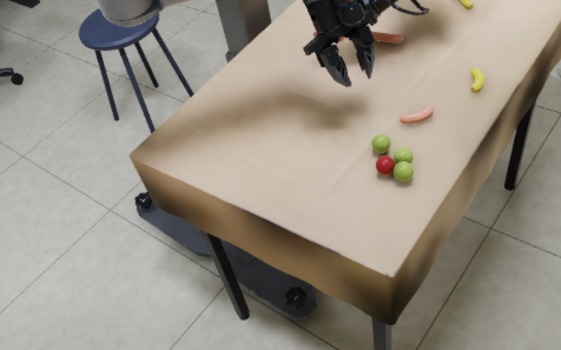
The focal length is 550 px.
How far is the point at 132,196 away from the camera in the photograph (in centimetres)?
209.4

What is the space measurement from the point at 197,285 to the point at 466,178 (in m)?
1.04

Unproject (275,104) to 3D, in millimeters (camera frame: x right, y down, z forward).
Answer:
(-12, -149, 1167)

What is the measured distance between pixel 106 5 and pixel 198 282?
3.535 feet

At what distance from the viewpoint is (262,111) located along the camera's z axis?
1159 mm

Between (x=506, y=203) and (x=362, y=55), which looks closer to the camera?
(x=362, y=55)

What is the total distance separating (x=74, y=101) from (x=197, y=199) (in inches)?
68.66

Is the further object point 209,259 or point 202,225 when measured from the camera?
point 209,259

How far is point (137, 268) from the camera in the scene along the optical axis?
1.86 m

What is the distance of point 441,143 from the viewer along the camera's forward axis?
3.339ft

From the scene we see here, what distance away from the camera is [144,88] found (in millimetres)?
2551

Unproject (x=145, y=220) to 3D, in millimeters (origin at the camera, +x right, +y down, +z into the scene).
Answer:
(-494, 168, 1998)

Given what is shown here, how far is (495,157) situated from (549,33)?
0.941 feet

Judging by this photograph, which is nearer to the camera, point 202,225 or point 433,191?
point 433,191

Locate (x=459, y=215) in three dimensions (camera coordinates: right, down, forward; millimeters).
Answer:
(340, 77, 1060)

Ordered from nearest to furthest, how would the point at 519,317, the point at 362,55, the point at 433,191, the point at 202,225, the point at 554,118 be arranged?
the point at 433,191 → the point at 362,55 → the point at 202,225 → the point at 519,317 → the point at 554,118

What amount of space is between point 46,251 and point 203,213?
1.13 metres

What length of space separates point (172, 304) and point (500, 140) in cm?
110.7

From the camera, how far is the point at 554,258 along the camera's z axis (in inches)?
64.76

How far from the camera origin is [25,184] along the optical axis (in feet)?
7.34

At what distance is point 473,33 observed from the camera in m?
1.22

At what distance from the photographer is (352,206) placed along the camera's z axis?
0.95m

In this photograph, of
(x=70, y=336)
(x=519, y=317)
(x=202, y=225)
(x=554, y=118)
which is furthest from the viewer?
(x=554, y=118)
